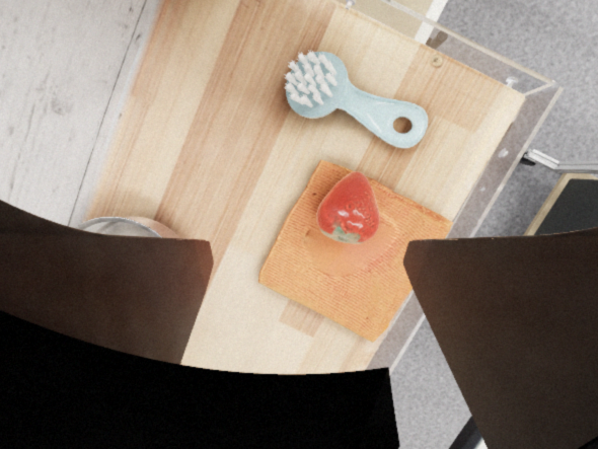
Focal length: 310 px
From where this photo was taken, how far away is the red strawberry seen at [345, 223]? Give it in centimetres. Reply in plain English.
Estimated at 18.3 cm.

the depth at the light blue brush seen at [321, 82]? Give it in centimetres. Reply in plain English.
Its depth is about 18.9 cm.

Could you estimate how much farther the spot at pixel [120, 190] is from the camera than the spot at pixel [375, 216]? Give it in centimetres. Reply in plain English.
4.6 cm farther.

